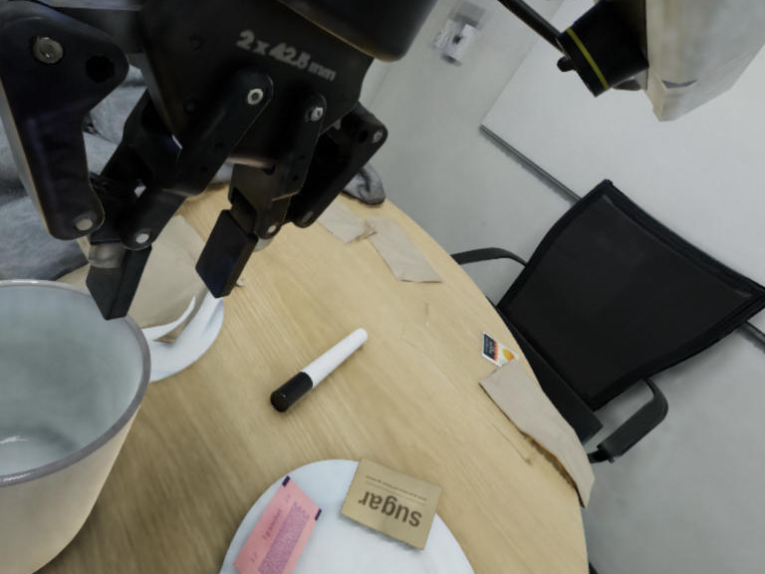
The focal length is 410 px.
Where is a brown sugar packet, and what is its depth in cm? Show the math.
Location: (379, 503)
Edges: (349, 487), (433, 518)
Span in pixels = √((433 − 349)² + (518 − 487)²) = 90 px
True span ≈ 7.0 cm
Distance = focal length × true span / span in pixels = 410 × 7.0 / 90 = 31.9 cm
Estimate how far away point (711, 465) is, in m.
0.98
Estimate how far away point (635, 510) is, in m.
1.09
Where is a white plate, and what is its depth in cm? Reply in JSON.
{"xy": [207, 328], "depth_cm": 36.0}
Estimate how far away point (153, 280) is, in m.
0.36
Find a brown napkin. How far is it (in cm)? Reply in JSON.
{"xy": [382, 236], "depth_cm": 68.0}
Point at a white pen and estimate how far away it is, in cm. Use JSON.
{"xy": [345, 351], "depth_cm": 40.1}
